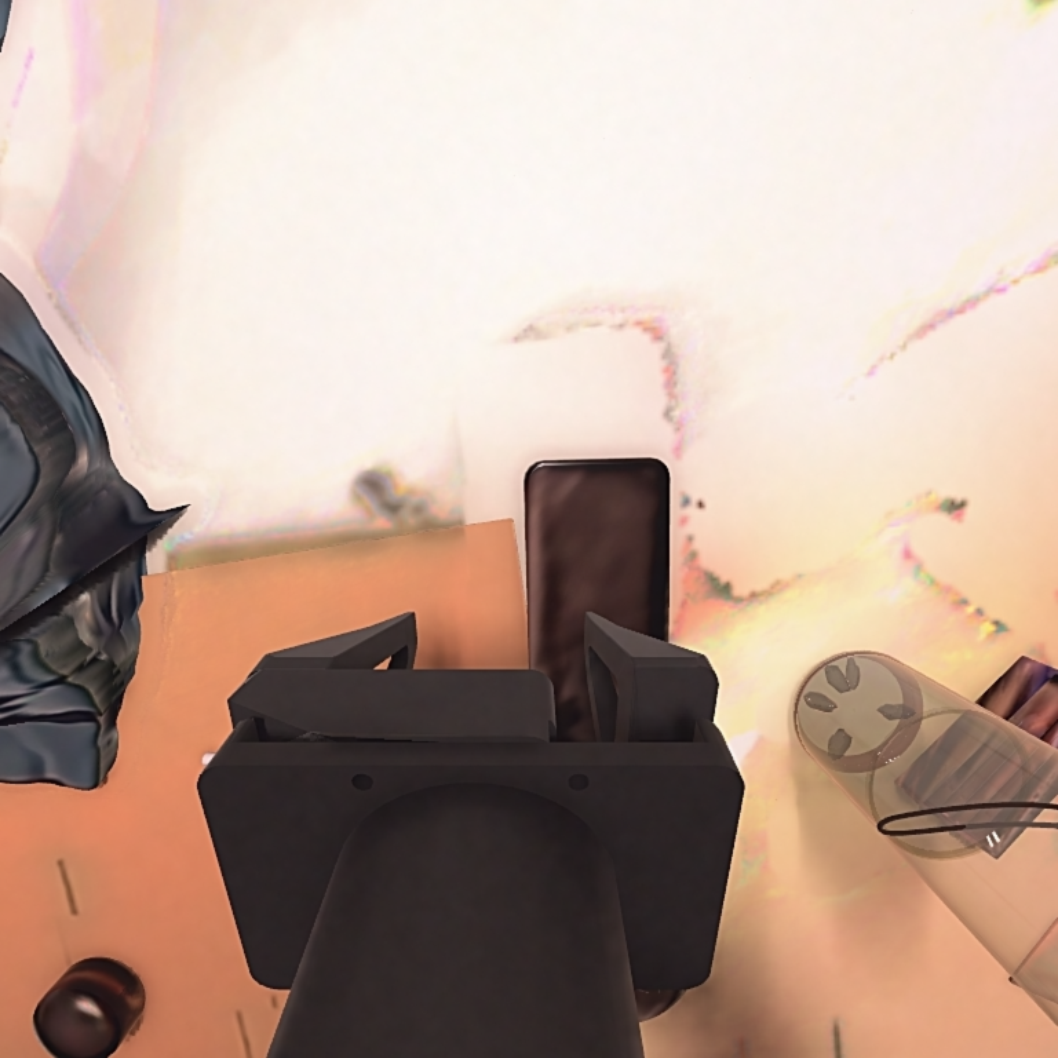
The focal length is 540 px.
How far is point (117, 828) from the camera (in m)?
0.324
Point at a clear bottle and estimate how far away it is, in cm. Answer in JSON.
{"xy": [960, 810], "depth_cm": 18.8}
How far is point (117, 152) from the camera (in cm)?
27.5
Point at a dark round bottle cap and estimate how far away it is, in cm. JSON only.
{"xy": [106, 985], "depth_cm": 32.2}
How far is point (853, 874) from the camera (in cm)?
32.9
